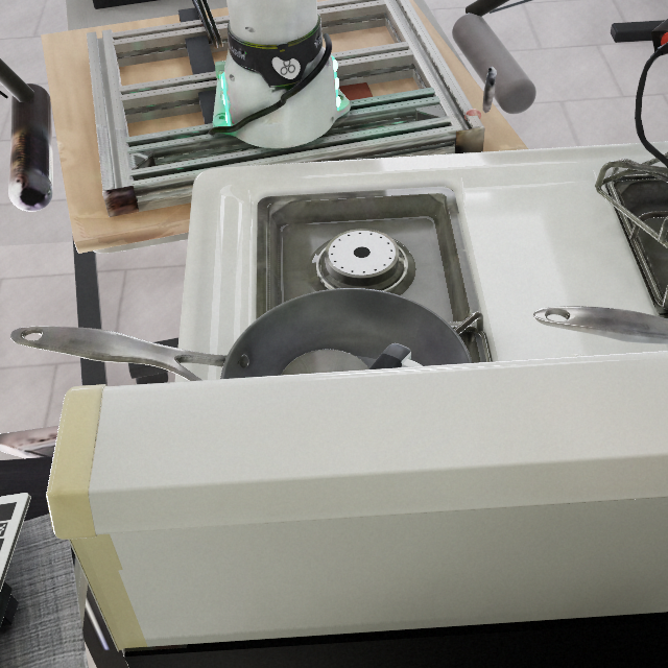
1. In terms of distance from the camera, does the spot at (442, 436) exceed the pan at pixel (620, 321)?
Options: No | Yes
No
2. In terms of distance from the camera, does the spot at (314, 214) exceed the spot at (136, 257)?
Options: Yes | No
No
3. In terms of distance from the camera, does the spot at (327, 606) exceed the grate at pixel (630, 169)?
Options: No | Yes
No
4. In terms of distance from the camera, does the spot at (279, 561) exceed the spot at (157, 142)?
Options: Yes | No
No
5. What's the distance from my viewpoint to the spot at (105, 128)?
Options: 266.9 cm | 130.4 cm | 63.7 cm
130.4 cm
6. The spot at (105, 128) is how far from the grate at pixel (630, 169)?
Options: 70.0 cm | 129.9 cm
70.0 cm
